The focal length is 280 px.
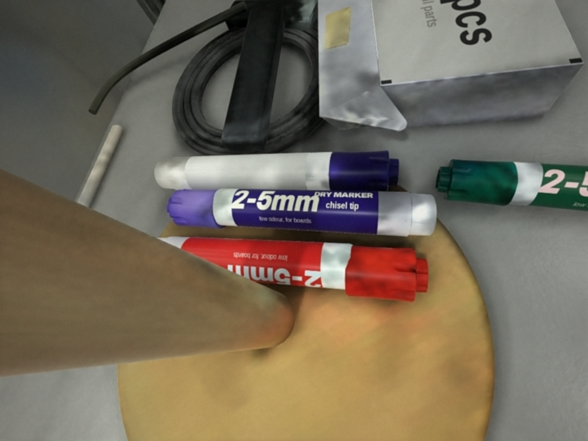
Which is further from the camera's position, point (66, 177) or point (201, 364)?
point (66, 177)

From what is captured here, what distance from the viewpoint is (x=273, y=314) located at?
3.78 inches

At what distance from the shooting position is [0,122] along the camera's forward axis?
59.5cm

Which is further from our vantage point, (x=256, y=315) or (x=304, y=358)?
(x=304, y=358)

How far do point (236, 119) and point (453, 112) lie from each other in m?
0.12

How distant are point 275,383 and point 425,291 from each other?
69mm

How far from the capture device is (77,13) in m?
0.73

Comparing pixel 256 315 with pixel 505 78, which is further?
pixel 505 78

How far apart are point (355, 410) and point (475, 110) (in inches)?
5.84

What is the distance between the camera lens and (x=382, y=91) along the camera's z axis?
0.14 metres

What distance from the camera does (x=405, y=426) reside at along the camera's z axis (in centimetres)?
9.8

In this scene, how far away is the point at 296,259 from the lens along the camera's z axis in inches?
4.37

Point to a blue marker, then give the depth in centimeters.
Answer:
[322,203], 11.8 centimeters

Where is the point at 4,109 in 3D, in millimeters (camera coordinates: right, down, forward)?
(-614, -236, 600)

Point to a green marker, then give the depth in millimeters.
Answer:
(541, 186), 114 millimeters

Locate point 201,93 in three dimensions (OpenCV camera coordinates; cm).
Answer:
(-7.0, -9.5, 21.2)

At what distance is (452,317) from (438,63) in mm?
113

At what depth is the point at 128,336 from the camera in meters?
0.04

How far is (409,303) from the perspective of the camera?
112 millimetres
